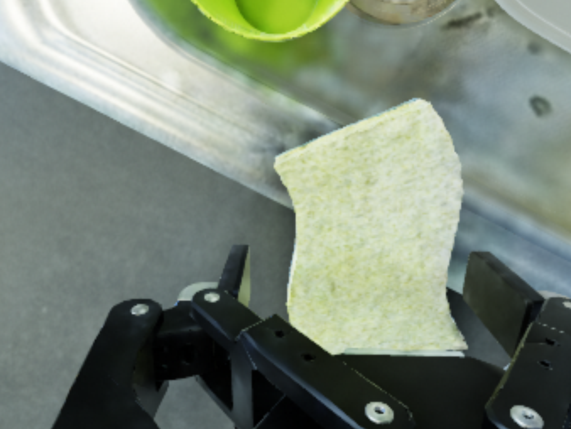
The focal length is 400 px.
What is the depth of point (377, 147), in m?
0.151
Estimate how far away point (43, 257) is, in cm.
19.4
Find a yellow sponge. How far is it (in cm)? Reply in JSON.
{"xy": [350, 257], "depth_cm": 16.8}
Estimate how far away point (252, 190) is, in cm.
18.2
